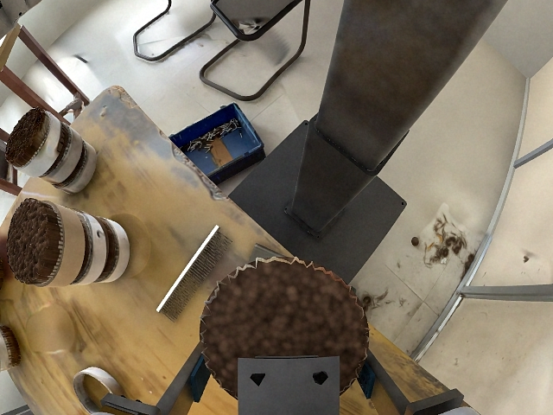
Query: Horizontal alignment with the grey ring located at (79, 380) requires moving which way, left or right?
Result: left
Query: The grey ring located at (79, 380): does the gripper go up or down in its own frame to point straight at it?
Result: down
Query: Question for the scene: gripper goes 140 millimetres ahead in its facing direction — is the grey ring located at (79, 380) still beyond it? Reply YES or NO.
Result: NO
